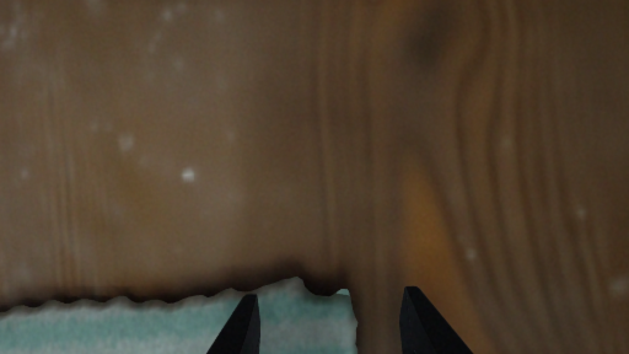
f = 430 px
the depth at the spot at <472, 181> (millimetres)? 131 millimetres
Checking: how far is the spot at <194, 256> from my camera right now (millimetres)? 147 millimetres
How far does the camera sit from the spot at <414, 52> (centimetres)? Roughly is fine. 13 centimetres
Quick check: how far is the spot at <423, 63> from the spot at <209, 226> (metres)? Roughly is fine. 0.09 metres
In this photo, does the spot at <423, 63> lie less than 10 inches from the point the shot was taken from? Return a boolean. true
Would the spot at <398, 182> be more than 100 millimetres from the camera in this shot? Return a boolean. true
